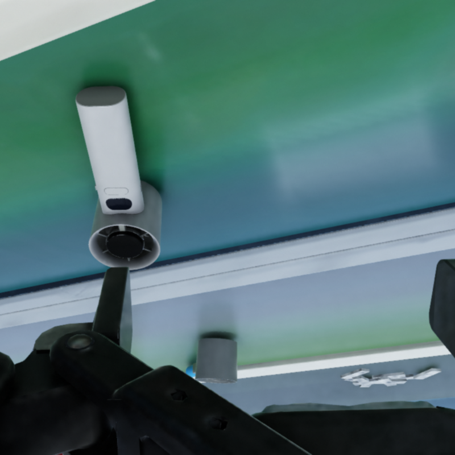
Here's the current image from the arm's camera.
distance from fingertips to the surface at (220,190) ... 317 mm
